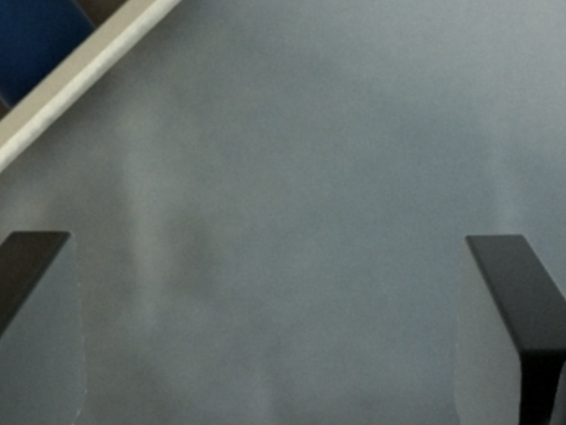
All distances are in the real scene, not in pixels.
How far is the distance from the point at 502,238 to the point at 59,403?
0.05 m

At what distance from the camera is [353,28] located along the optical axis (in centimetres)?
29.4

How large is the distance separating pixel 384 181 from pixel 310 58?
3.9 centimetres

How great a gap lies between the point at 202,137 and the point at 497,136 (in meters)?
0.08

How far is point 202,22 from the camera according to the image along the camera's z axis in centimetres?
28.5

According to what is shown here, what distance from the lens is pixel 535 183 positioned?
0.30 metres

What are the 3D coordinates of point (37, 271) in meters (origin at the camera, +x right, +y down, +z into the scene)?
(-0.025, 0.006, 0.109)

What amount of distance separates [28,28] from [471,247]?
0.16 metres

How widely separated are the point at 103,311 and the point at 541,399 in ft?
0.67

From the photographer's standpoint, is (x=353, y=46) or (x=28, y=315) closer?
(x=28, y=315)

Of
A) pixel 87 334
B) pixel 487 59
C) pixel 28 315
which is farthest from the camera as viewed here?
pixel 487 59

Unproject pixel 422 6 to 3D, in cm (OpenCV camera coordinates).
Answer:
(3.9, -5.7, 29.7)

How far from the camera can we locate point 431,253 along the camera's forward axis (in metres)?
0.30

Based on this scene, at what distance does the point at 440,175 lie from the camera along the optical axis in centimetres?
29.9

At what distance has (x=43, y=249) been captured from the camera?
0.12 metres

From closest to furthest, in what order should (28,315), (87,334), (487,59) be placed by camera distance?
(28,315) < (87,334) < (487,59)

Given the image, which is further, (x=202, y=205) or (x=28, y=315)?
(x=202, y=205)

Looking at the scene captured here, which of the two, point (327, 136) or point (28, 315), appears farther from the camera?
point (327, 136)

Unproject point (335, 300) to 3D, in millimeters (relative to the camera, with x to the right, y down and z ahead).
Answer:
(15, 24, 294)

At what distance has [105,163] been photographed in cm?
28.1

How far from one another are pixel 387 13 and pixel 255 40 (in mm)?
38

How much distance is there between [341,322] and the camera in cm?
29.4

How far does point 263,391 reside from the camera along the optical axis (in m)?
0.29
